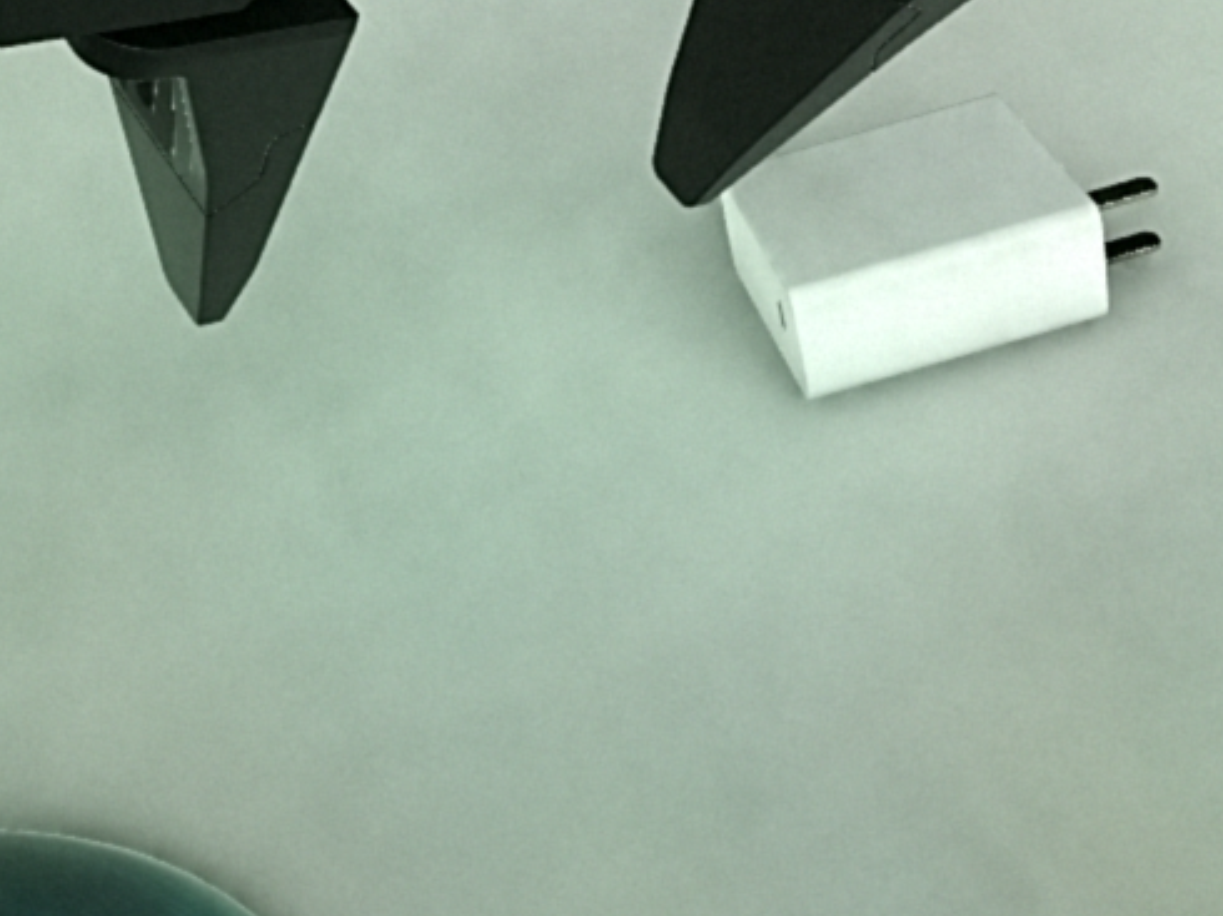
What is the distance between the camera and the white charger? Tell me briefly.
Close to 17.2 inches.
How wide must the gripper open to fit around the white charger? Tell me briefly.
Best guess: 3.2 inches.
